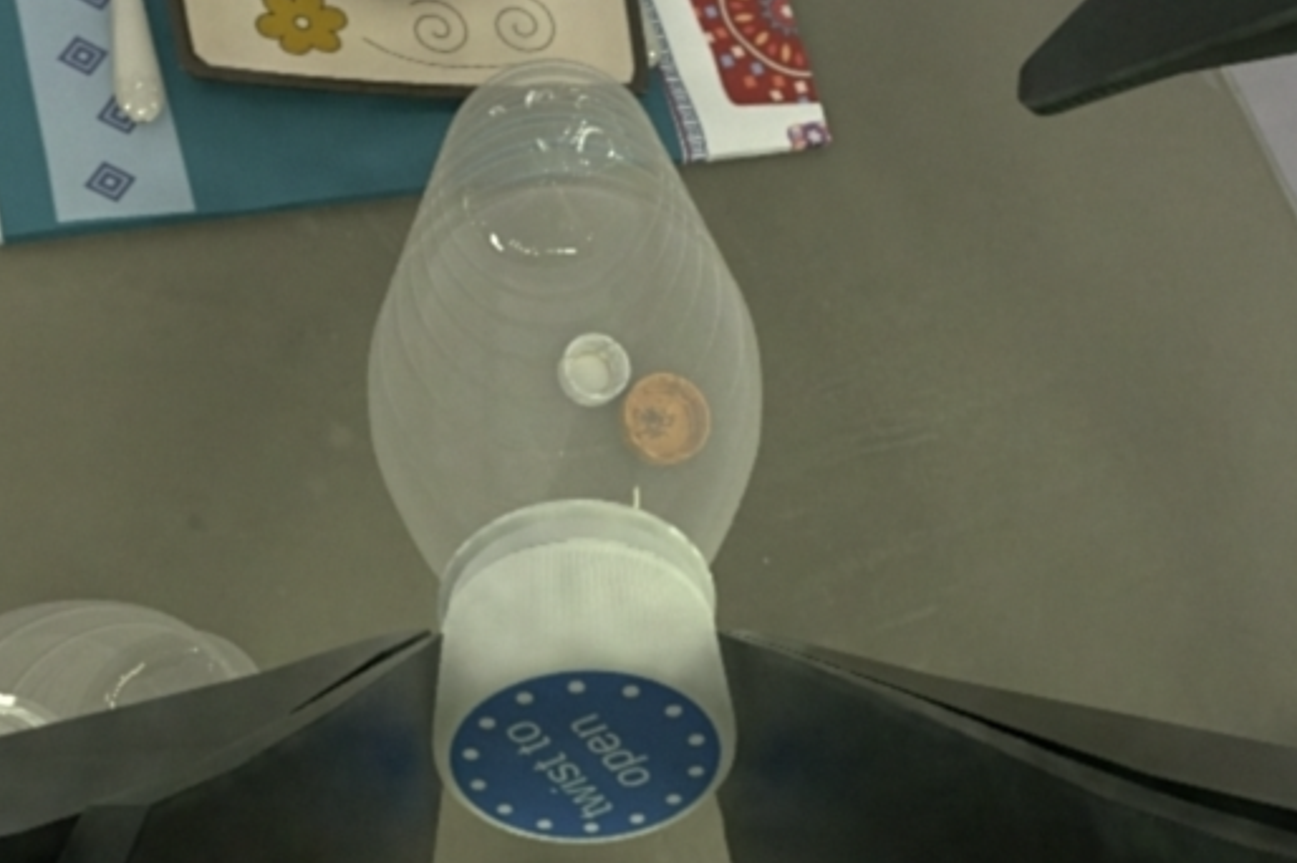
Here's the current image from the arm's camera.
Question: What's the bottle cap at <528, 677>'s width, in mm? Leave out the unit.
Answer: 28

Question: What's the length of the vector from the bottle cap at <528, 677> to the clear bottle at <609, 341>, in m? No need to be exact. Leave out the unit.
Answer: 0.05

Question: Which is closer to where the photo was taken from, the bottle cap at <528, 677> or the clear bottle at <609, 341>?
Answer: bottle cap

